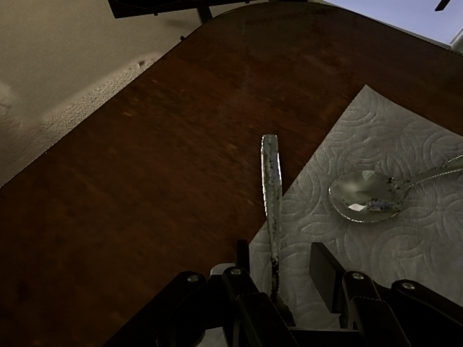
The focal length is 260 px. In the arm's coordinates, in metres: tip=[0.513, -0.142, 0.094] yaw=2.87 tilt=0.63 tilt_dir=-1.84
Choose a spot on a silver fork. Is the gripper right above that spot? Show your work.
Silver fork: at (268, 181)
Spot straight below the gripper: (276, 256)
Error right in the picture ≈ -0.003 m
Error up in the picture ≈ 0.054 m
Picture right, in the arm's axes = (cos(yaw), sin(yaw)) = (cos(2.87), sin(2.87)) = (-0.963, 0.268)
Picture up, in the arm's axes = (-sin(yaw), cos(yaw)) = (-0.268, -0.963)
Move = error right × picture right + error up × picture up = -0.003 × (-0.963, 0.268) + 0.054 × (-0.268, -0.963) = (-0.012, -0.053) m
Target = tip + move = (0.513, -0.142) + (-0.012, -0.053) = (0.501, -0.195) m
Distance to move = √((-0.012)² + (-0.053)²) = 0.054 m
Lined up (within 0.02 m)? 0.054 ≥ 0.02, so no
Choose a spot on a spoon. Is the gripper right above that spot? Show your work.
Spoon: at (383, 191)
Spot straight below the gripper: (276, 256)
Error right in the picture ≈ 0.084 m
Error up in the picture ≈ 0.051 m
Picture right, in the arm's axes = (cos(yaw), sin(yaw)) = (cos(2.87), sin(2.87)) = (-0.963, 0.268)
Picture up, in the arm's axes = (-sin(yaw), cos(yaw)) = (-0.268, -0.963)
Move = error right × picture right + error up × picture up = 0.084 × (-0.963, 0.268) + 0.051 × (-0.268, -0.963) = (-0.095, -0.027) m
Target = tip + move = (0.513, -0.142) + (-0.095, -0.027) = (0.418, -0.169) m
Distance to move = √((-0.095)² + (-0.027)²) = 0.099 m
Lined up (within 0.02 m)? 0.099 ≥ 0.02, so no
